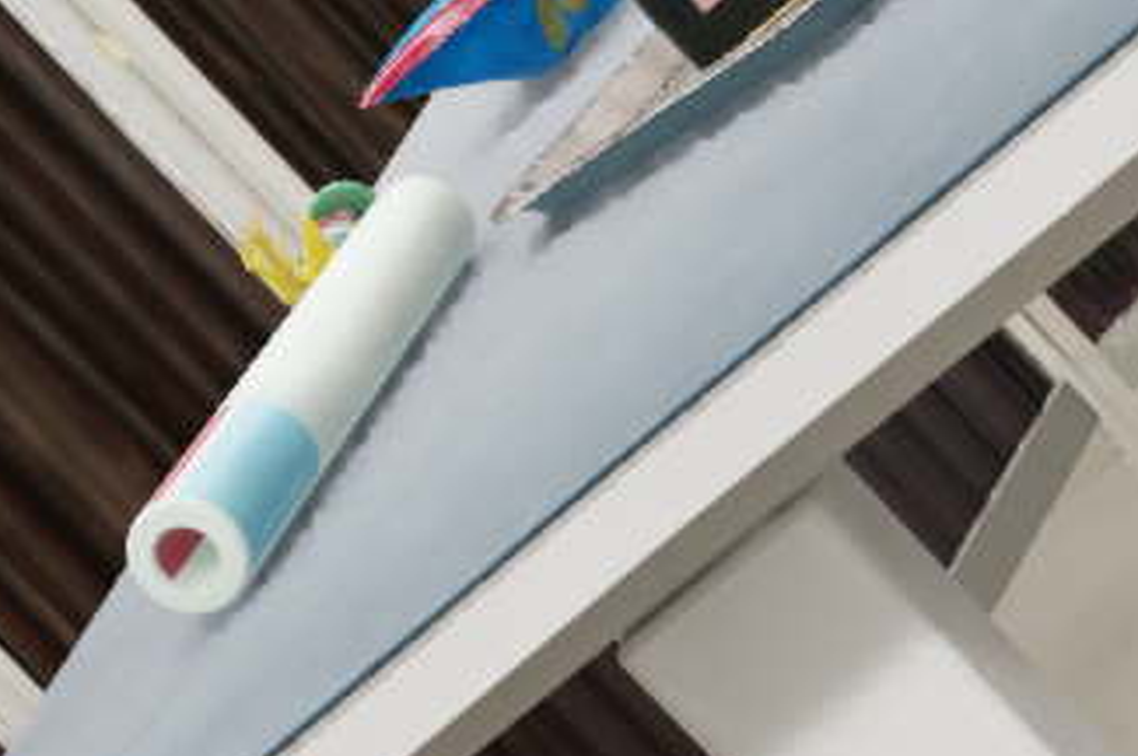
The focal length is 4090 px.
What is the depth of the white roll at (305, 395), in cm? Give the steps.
Actual span ≈ 4.3 cm
Edge pixels: (255, 361), (353, 428)
Apparent span = √((353 − 255)² + (428 − 361)²) = 119 px
Distance from the camera = focal length × actual span / apparent span = 4090 × 4.3 / 119 = 147.8 cm
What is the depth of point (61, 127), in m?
2.512
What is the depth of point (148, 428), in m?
2.489
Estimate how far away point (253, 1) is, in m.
2.640
